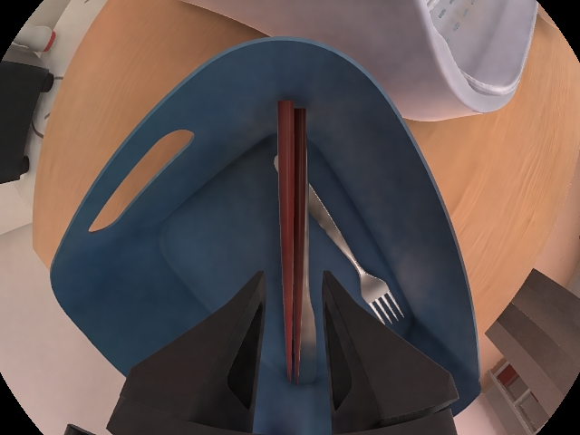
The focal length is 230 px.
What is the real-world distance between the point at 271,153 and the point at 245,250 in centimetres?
7.3

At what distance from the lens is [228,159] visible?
0.449 ft

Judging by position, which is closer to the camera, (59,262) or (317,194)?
(59,262)

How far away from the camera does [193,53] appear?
0.428 ft

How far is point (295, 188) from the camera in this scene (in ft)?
0.330

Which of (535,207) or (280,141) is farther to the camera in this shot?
(535,207)

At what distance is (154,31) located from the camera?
0.404 feet

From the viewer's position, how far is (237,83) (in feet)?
0.202

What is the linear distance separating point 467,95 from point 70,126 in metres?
0.317

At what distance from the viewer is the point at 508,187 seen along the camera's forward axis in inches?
5.67

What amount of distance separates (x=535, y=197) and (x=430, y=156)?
0.546 ft

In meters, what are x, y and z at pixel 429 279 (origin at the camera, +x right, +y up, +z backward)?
(0.072, -0.032, -0.099)

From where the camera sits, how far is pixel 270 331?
18.4 cm

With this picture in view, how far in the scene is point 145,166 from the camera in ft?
0.505

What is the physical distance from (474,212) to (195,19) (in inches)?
11.25

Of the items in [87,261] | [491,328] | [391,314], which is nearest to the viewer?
[87,261]

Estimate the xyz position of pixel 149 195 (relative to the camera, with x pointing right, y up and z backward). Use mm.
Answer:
(-69, 11, -96)
